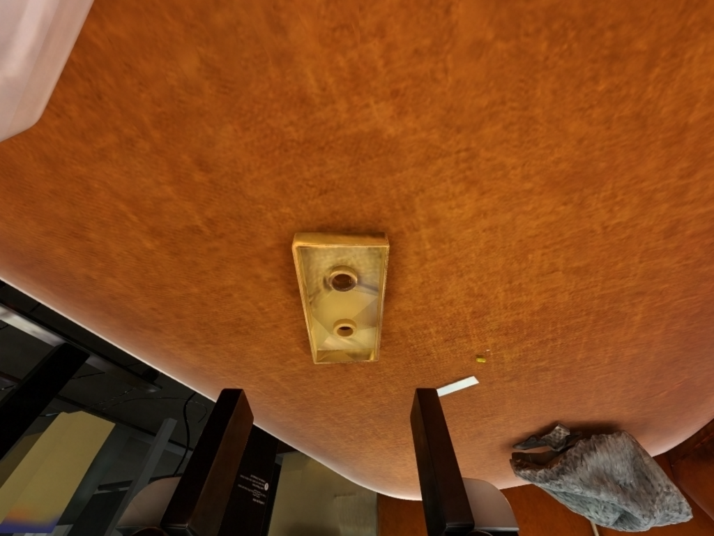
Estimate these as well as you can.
The surface at 254,88 is at a depth of 8.2 centimetres.
The shallow rectangular tray seen at 358,261 appears at a camera distance of 12.5 centimetres.
Between the grey cloth seen at 620,486 and the surface at 450,243, the object deeper in the scene is the grey cloth seen at 620,486.
Of the surface at 139,238 and the surface at 423,17, the more distant from the viewpoint is the surface at 139,238.
Comparing the surface at 69,344 and the surface at 594,261, the more distant object is the surface at 69,344.
The surface at 608,429 is at a depth of 29.4 centimetres.
The surface at 608,429 and the grey cloth seen at 620,486 are 6.3 centimetres apart.
The distance of the shallow rectangular tray seen at 358,261 from the surface at 450,243 is about 4.4 centimetres.
